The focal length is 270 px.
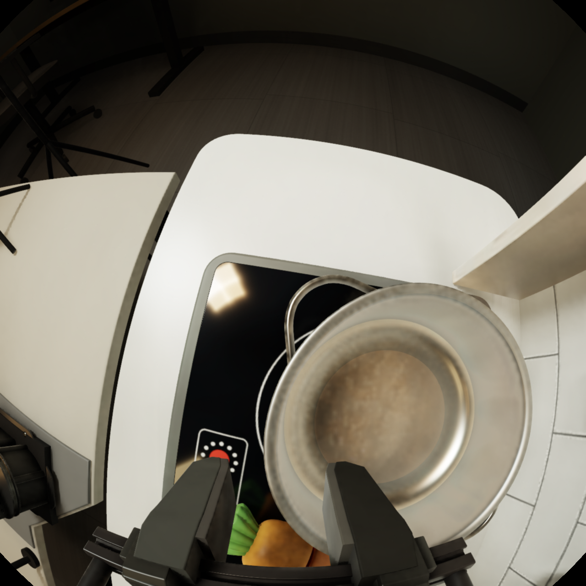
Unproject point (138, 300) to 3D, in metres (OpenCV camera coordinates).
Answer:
(-0.100, 0.005, 0.155)

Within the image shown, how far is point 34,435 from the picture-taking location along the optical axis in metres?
0.215

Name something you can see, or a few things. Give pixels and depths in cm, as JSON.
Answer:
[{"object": "pot", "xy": [412, 409], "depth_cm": 13.3}]

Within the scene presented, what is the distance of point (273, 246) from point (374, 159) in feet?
0.371

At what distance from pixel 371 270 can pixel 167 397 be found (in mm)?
145

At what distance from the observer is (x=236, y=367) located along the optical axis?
14.1 centimetres

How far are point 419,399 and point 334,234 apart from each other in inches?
4.49

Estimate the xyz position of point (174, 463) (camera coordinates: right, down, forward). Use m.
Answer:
(-0.068, 0.098, 0.123)

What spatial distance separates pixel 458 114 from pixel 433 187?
1.465 metres

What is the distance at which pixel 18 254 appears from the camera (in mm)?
306

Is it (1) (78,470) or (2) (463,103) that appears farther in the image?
(2) (463,103)

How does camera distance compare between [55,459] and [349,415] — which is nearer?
[349,415]

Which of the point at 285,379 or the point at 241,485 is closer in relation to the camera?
the point at 285,379

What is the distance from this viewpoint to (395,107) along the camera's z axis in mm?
1020

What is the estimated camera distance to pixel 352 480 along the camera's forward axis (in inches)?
2.53

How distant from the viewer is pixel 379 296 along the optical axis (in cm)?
9.8

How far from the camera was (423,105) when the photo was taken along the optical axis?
1044 millimetres

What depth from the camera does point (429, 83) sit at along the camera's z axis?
113.8 cm
